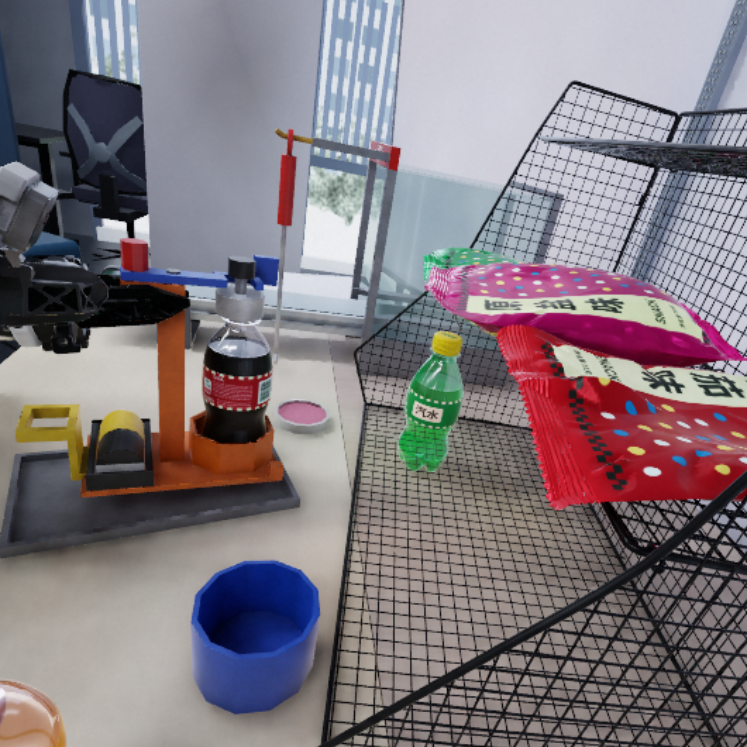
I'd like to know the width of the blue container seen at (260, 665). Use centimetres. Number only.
7.3
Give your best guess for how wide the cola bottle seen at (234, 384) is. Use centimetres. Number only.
5.9
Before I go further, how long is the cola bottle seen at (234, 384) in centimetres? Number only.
10.8
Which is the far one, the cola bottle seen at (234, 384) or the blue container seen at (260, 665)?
cola bottle
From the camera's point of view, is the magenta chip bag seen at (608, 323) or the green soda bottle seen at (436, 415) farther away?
green soda bottle
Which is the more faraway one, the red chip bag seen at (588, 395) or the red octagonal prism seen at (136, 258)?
red octagonal prism
